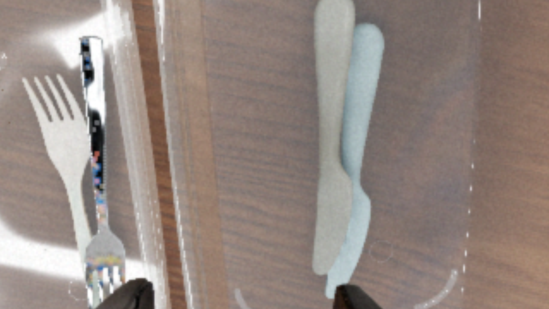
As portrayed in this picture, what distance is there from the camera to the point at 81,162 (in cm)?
25.0

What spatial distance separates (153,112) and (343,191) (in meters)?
0.120

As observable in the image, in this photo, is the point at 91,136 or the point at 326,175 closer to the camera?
the point at 91,136

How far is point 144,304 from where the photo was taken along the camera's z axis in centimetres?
8.7

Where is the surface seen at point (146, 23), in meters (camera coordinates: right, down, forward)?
(-0.072, -0.074, 0.237)

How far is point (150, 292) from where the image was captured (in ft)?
0.295

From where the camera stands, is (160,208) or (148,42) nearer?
(148,42)

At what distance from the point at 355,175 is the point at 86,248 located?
0.166 metres

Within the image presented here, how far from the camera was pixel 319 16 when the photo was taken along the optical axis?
23.6 cm

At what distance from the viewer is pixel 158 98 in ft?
0.823

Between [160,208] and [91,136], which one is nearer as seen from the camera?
[91,136]

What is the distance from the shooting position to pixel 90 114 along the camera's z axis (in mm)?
237

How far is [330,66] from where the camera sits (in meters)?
0.242

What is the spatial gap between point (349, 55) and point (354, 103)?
0.030 meters

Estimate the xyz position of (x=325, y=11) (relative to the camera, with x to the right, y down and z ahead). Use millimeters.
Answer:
(26, -77, 234)

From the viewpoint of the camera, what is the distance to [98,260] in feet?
0.883

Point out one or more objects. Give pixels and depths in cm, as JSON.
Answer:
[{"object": "silver fork", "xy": [93, 72], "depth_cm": 23.3}, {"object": "light grey knife", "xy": [333, 218], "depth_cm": 27.5}, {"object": "white fork", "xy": [72, 162], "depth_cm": 25.0}]
